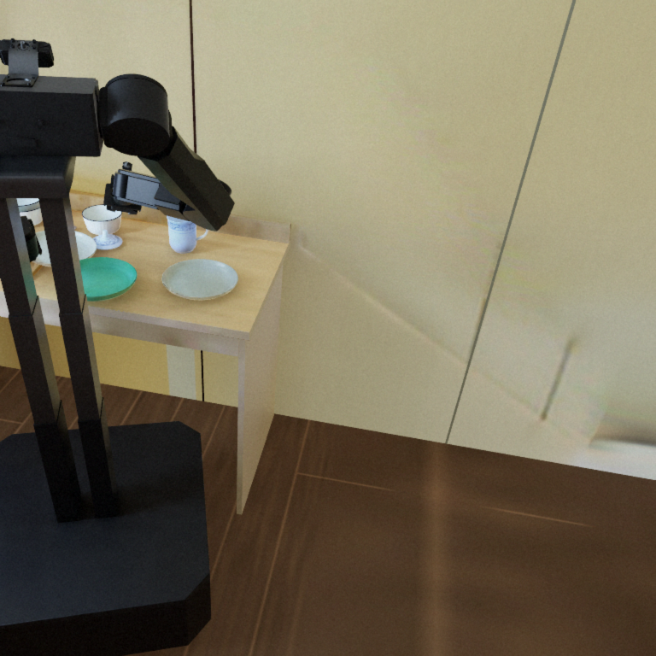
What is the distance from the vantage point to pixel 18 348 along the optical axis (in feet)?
4.185

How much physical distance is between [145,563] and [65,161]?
0.971 m

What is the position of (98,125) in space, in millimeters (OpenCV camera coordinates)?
(-432, -382, 1167)

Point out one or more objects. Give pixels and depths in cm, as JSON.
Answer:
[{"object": "grey green plate", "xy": [192, 281], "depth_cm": 166.3}]

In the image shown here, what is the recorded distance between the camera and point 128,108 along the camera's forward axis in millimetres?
1141

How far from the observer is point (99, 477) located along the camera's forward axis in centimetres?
153.5

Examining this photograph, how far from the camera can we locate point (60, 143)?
45.10 inches

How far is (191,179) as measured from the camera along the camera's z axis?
4.462 ft

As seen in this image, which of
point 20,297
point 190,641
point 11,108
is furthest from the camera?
point 190,641

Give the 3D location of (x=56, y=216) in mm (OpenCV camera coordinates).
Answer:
(-497, -204, 1135)

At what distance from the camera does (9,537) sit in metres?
1.552

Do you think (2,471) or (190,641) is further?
(2,471)

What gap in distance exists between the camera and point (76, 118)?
3.693 ft

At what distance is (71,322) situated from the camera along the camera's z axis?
4.156 ft

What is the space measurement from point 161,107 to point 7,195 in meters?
0.323

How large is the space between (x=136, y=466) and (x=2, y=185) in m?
0.952

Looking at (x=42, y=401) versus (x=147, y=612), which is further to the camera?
(x=147, y=612)

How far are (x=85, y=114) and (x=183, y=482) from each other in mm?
1029
